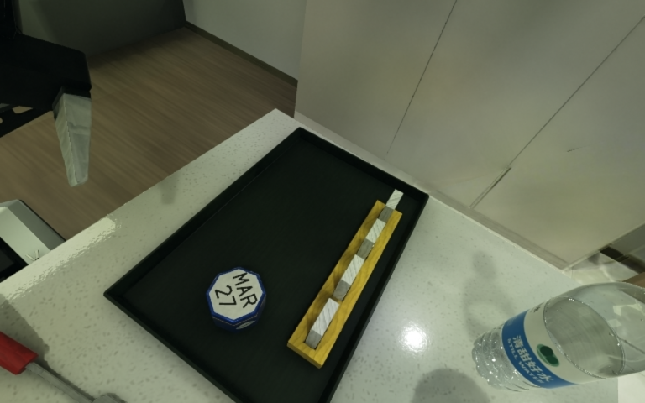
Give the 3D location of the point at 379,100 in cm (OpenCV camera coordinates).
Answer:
(28.2, -50.4, 149.4)

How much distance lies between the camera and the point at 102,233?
0.36 m

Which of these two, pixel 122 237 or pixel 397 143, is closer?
pixel 122 237

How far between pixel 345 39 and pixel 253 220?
128.8 cm

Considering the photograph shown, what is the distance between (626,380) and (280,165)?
1693 mm

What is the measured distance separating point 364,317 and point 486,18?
1.19 metres

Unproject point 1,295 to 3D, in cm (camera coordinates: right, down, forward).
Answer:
(-32.2, 9.5, 30.1)

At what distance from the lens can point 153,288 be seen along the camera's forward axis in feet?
1.06

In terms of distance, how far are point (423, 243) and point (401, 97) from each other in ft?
3.80

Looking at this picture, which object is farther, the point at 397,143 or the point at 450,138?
the point at 397,143

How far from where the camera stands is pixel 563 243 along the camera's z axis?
4.601 ft

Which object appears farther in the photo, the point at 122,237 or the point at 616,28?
the point at 616,28

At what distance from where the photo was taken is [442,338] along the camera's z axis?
1.138ft

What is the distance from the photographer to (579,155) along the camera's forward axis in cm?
115.7

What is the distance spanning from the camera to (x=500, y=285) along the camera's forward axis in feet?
1.33

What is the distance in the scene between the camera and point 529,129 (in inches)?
47.20

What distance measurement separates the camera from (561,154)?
3.896ft

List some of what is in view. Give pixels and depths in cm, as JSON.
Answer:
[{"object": "clear water bottle", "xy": [602, 331], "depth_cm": 20.8}]
